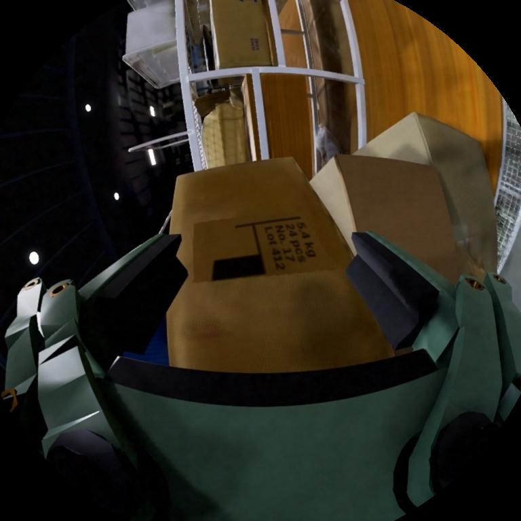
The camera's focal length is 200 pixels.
[INFO] gripper tip distance to point 477,231: 40 cm
[INFO] point 475,265 left or right of hand: Right
[INFO] claw alignment to point 484,260: Right: 43 cm, down: 6 cm
[INFO] Image up/down needed from the tool axis for point 475,265: Down
[INFO] depth at point 475,265: 21 cm
